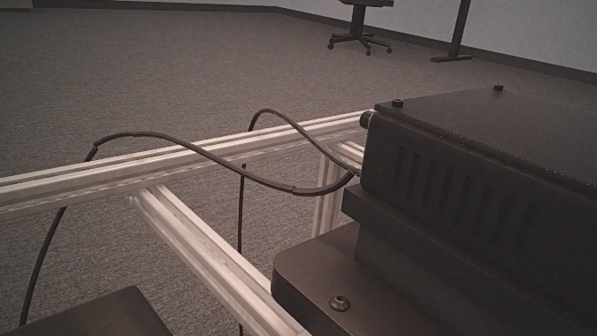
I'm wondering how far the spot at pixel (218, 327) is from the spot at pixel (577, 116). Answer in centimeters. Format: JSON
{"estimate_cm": 81.1}
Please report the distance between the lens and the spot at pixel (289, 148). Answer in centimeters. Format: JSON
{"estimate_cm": 39.1}
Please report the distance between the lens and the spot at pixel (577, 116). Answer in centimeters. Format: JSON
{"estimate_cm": 17.8}
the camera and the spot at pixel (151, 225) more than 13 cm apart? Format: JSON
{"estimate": true}
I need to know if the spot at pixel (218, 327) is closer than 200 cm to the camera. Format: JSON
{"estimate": true}
